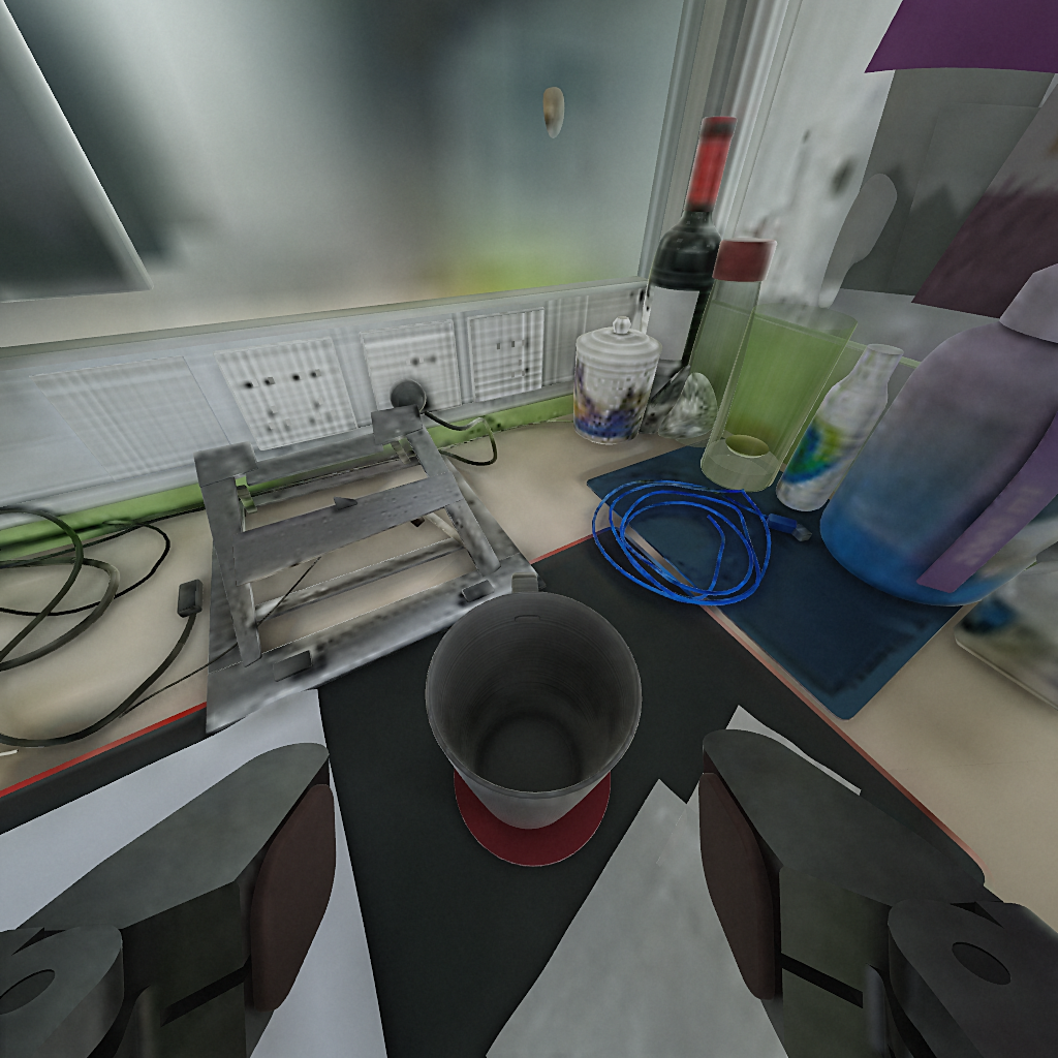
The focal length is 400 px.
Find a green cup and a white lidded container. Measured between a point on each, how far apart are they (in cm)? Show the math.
Green cup: pixel (779, 356), depth ≈ 33.9 cm
White lidded container: pixel (607, 395), depth ≈ 44.6 cm
Offset across the image ≈ 12.4 cm
Depth offset = 44.6 - 33.9 = 10.7 cm
Distance = √(offset across the image² + depth offset²) = √(12.4² + 10.7²) = 16.4 cm
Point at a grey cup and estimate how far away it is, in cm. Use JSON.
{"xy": [506, 716], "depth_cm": 24.3}
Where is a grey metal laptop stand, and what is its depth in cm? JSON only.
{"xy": [371, 636], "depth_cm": 28.7}
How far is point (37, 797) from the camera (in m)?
0.216
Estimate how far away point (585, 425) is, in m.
0.486
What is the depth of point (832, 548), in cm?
34.9
